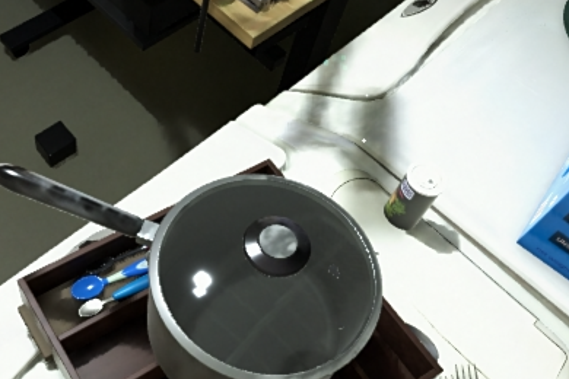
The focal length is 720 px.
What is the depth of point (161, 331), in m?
0.590
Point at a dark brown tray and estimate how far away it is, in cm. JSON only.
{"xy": [121, 347], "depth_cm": 71.1}
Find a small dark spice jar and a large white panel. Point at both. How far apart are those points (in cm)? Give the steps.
Small dark spice jar: pixel (422, 178), depth ≈ 76.9 cm
Large white panel: pixel (431, 5), depth ≈ 114.4 cm
Offset in the image plane ≈ 30.3 cm
Depth offset = 114.4 - 76.9 = 37.5 cm
Distance = √(offset in the image plane² + depth offset²) = √(30.3² + 37.5²) = 48.2 cm
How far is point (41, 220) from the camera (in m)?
1.782
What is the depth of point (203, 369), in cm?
56.4
